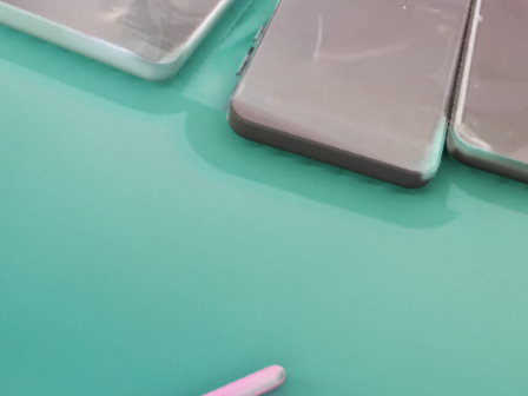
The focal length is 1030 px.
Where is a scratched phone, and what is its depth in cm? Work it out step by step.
Position in the image: (343, 78)
Opposite edges: (270, 19), (457, 77)
Size in pixels = sqrt((457 - 270)^2 + (77 - 19)^2) = 196 px
True size ≈ 7.3 cm
Depth = focal length * true size / size in pixels = 1030 * 7.3 / 196 = 38.4 cm
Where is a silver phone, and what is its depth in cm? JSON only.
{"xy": [149, 11], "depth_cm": 37.8}
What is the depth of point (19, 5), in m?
0.366
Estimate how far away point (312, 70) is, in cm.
37.2
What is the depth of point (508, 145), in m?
0.363
